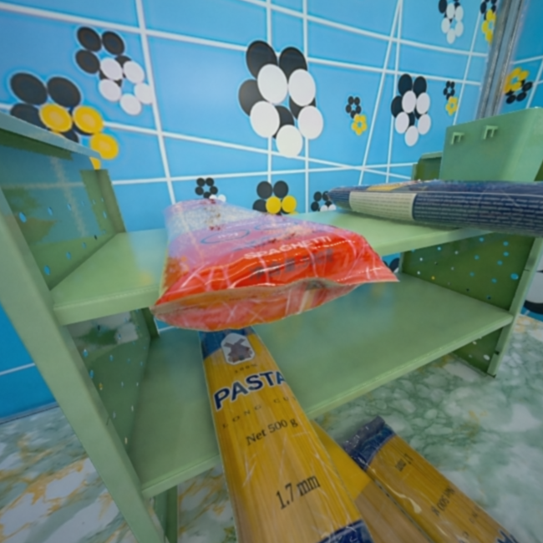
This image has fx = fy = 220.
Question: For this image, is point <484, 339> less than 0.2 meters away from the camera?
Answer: No

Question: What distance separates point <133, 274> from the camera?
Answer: 0.140 meters

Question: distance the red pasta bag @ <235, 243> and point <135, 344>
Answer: 0.243 meters

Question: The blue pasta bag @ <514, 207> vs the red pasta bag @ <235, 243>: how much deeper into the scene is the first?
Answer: 0.069 meters

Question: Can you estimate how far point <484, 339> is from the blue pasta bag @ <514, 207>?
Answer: 0.326 meters

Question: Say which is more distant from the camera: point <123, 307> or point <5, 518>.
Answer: Point <5, 518>

